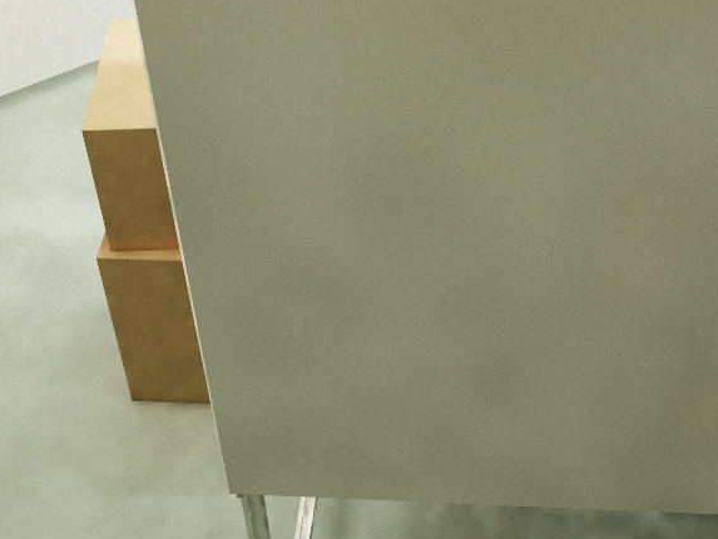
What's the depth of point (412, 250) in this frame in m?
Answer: 1.76
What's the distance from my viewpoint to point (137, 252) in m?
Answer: 2.97
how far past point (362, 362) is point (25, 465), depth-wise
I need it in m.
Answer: 1.24
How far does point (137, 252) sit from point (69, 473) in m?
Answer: 0.54
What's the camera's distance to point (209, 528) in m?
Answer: 2.98
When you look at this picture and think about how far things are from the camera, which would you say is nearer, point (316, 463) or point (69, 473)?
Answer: point (316, 463)
